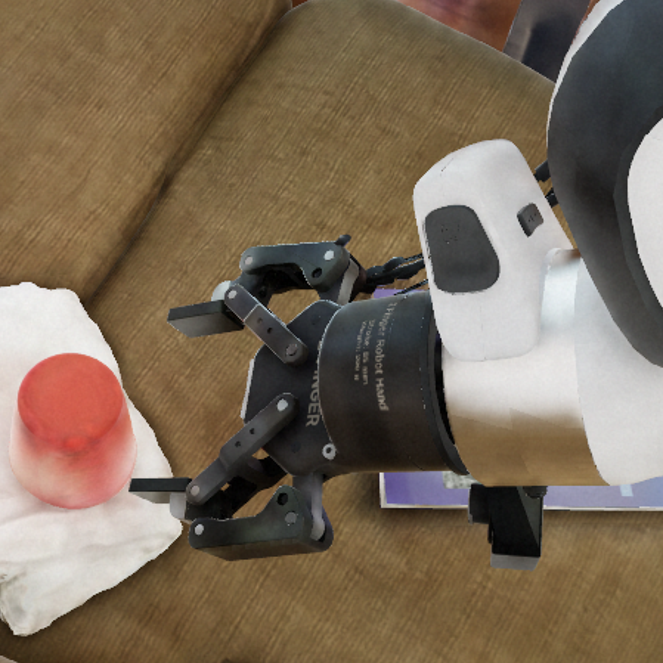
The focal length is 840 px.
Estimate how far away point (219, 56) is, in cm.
66.9
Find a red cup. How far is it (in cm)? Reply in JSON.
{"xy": [61, 457], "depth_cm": 45.5}
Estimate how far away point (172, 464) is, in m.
0.554
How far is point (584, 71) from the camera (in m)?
0.216
